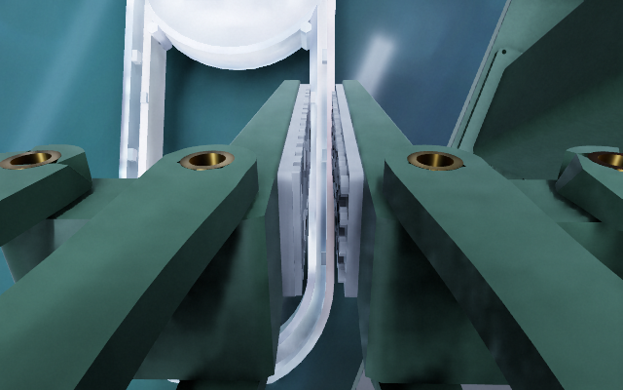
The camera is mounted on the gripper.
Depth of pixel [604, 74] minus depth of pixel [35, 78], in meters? 0.146 meters
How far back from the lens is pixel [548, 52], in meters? 0.431 meters
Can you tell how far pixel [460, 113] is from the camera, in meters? 0.150 meters
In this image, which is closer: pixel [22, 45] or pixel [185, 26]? pixel [185, 26]
